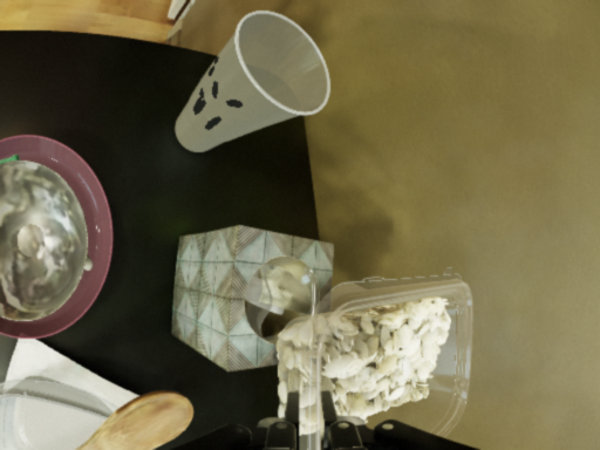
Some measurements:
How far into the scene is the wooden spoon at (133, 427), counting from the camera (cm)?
15.1 centimetres
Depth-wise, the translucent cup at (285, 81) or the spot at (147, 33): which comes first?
the translucent cup at (285, 81)
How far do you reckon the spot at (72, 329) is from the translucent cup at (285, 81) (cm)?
32.7 centimetres
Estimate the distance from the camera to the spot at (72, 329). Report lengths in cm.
20.4 centimetres
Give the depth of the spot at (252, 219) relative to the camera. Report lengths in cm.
37.2 centimetres
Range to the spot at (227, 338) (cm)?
19.2 centimetres
